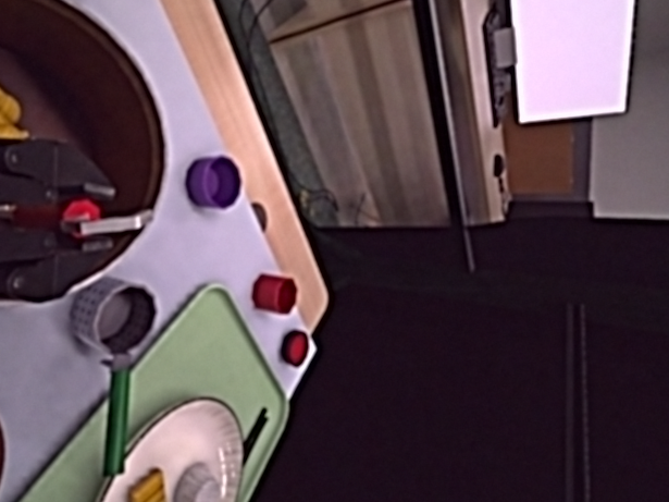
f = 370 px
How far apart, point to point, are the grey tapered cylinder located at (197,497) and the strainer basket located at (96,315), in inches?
9.0 in

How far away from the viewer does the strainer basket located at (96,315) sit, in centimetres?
26.0 cm

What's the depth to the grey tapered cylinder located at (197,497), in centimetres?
38.3 cm

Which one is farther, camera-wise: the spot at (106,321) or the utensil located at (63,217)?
the spot at (106,321)

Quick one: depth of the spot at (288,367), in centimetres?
58.0 cm

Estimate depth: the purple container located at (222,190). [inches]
16.0 in

